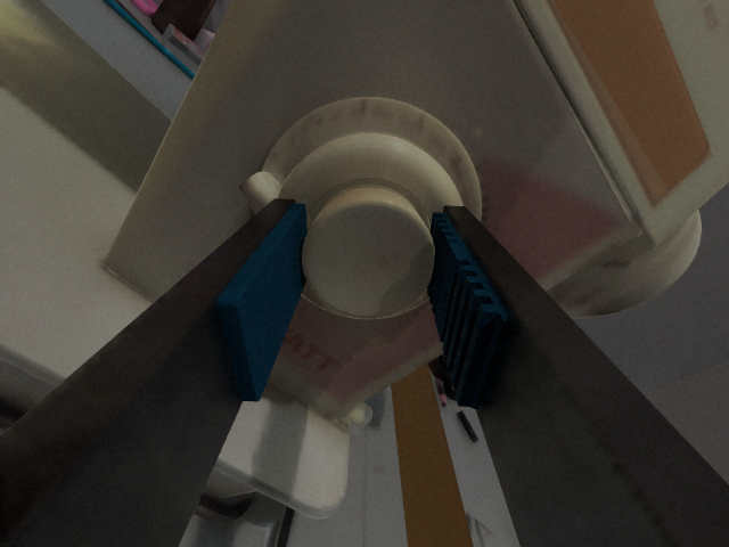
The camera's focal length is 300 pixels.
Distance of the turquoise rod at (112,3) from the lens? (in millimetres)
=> 397
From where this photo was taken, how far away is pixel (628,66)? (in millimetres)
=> 83
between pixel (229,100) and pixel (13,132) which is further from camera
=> pixel (13,132)
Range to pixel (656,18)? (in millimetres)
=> 80
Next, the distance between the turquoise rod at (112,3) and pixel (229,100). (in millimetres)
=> 522
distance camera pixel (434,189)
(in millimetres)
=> 81
